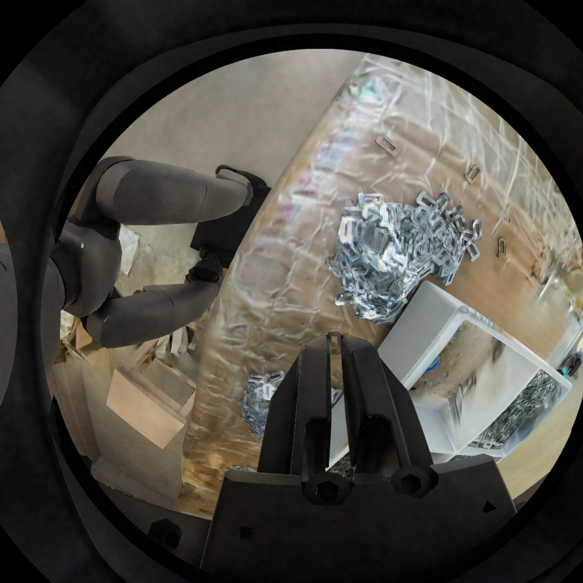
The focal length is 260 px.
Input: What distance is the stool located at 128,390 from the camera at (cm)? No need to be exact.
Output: 70 cm
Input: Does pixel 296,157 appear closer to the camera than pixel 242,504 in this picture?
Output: No
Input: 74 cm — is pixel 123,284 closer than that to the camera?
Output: No
